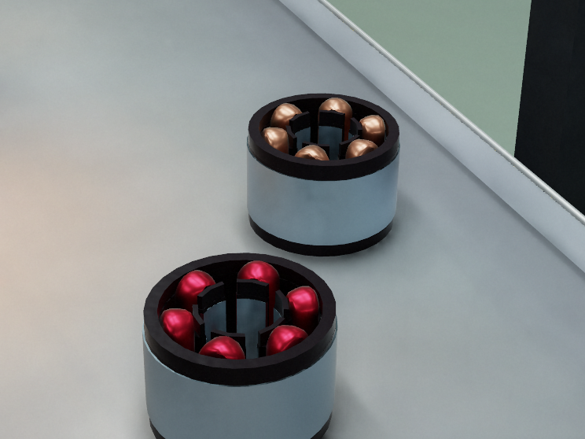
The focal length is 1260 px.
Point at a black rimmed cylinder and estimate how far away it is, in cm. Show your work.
Pixel: (207, 378)
Edges: (143, 345), (337, 345)
Apparent size = 337 − 143 = 194 px
True size ≈ 3.4 cm
Distance from the camera = focal length × true size ÷ apparent size = 1260 × 3.4 ÷ 194 = 22.1 cm
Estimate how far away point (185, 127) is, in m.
0.337
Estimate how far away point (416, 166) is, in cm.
32.5
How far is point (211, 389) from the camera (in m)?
0.217
